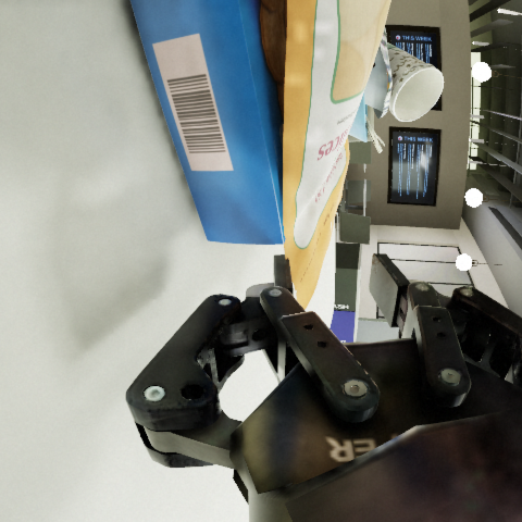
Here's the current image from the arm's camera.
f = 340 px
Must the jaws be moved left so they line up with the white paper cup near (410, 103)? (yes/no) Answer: no
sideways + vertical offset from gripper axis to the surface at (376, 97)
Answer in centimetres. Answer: The alignment correction needed for the surface at (376, 97) in the gripper's frame is 11.2 cm to the right and 11.2 cm up.
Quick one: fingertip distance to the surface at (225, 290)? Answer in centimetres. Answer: The surface at (225, 290) lies roughly 5.8 cm from the fingertips.
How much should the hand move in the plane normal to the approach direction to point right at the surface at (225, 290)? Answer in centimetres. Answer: To line the gripper up with the surface at (225, 290) in its own frame, it should move 5.5 cm to the left and 1.6 cm down.
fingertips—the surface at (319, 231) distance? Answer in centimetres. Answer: The straight-line distance between the gripper tips and the surface at (319, 231) is 3.8 cm.
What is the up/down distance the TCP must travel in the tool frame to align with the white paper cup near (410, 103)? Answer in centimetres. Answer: Relative to where the jaws point in the wrist view, the white paper cup near (410, 103) is 11.1 cm up.
